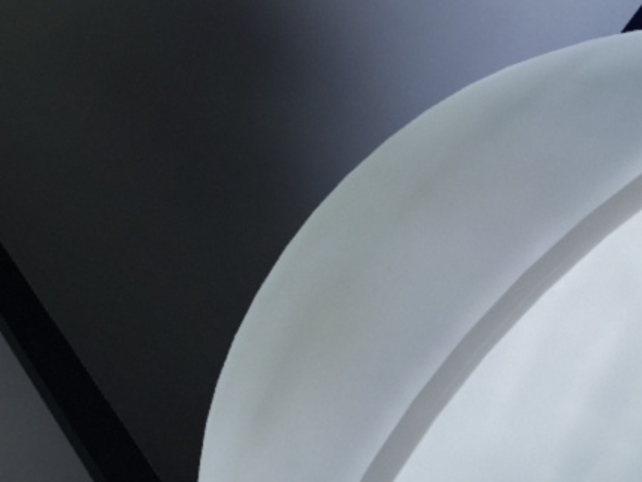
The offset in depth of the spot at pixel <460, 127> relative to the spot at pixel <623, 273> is -5.8 centimeters.
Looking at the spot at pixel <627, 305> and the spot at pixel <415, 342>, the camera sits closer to the spot at pixel <415, 342>.
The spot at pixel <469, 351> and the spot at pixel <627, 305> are 9.1 centimeters apart.
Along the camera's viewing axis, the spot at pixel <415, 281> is 9.9 centimeters out.
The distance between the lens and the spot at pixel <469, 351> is 8.9 centimeters.
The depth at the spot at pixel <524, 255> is 9.2 centimeters.
